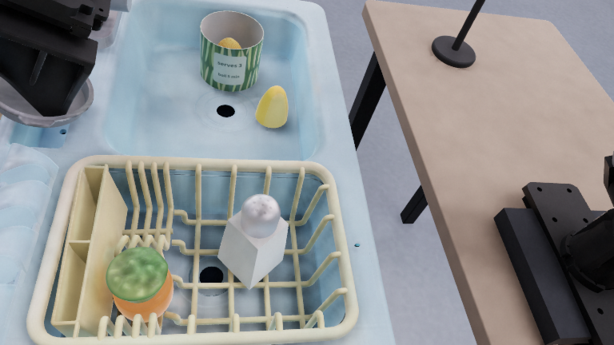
What's farther from the viewpoint: the point at <428, 159> or the white container at pixel <253, 252>? Looks like the point at <428, 159>.
In this picture, how far from the camera is the orange green toy at pixel <148, 272> in cm? Round it. It's roughly 25 cm from the lens.
Report the depth value at the green can at pixel <218, 69>. In cm, please. Round it. The camera is 43 cm from the green can at pixel <218, 69>.
What depth does the camera see the yellow dish rack at pixel <94, 206> at in cm? Round it. Depth: 32 cm.
Does the gap between the lens and the point at <16, 89> exceed 20 cm? Answer yes or no. yes
